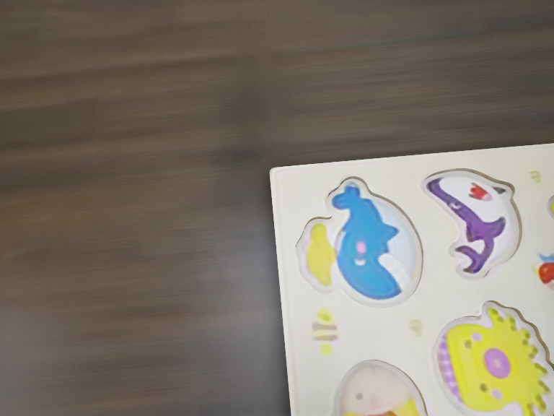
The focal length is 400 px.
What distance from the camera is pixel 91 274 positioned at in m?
0.227

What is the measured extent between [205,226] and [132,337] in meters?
0.072

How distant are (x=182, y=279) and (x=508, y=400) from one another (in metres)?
0.174

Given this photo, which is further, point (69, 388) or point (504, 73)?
point (504, 73)

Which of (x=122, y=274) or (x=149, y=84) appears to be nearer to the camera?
(x=122, y=274)

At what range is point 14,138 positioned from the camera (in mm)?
269

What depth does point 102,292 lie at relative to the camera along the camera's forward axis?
223mm

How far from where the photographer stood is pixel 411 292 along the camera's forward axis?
213mm

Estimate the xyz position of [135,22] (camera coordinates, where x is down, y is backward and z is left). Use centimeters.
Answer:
(-14.3, -30.9, 11.0)

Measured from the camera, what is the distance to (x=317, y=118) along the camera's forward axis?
265 millimetres

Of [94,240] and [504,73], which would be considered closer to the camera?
[94,240]

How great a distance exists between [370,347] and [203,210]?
0.397ft

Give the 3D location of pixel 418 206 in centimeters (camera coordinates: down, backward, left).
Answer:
(-0.1, -22.9, -8.1)

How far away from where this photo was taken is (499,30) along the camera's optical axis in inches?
11.39

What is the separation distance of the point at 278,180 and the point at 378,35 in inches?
5.60

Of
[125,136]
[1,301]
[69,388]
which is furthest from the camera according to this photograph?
[125,136]

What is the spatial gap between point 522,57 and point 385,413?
252mm

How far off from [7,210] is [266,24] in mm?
219

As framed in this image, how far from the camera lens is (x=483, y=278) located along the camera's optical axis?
211mm

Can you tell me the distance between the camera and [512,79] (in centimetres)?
27.1

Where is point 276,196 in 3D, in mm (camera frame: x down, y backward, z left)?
(-7, -235, 0)

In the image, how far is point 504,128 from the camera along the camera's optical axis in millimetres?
255

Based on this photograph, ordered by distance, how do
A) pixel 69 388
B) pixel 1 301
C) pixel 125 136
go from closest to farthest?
pixel 69 388, pixel 1 301, pixel 125 136
